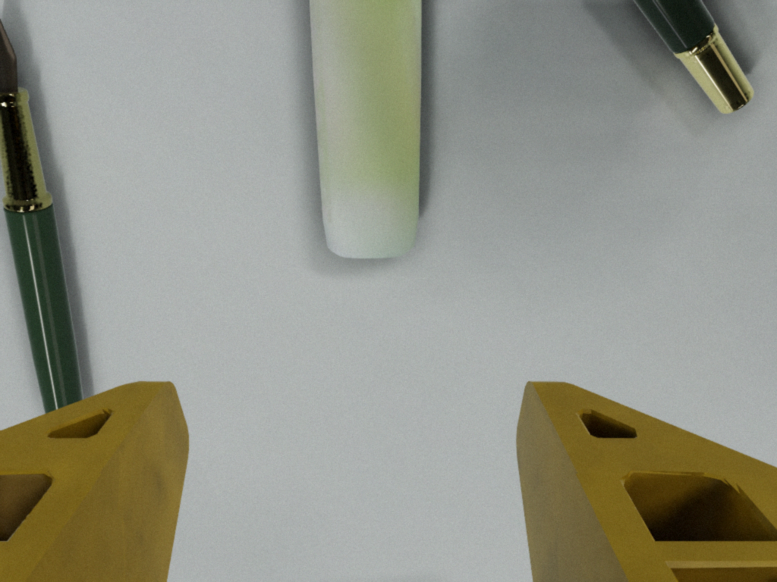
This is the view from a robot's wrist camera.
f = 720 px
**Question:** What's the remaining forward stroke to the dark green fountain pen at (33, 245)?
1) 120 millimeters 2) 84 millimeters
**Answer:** 2) 84 millimeters

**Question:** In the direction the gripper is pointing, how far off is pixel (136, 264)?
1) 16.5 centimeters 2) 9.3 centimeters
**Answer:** 2) 9.3 centimeters

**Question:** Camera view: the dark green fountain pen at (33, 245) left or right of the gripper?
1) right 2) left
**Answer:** 2) left

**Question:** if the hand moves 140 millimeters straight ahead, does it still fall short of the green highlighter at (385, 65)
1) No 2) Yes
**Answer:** 1) No

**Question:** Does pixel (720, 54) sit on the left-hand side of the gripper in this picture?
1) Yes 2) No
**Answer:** 2) No

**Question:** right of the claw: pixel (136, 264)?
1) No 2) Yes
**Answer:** 1) No

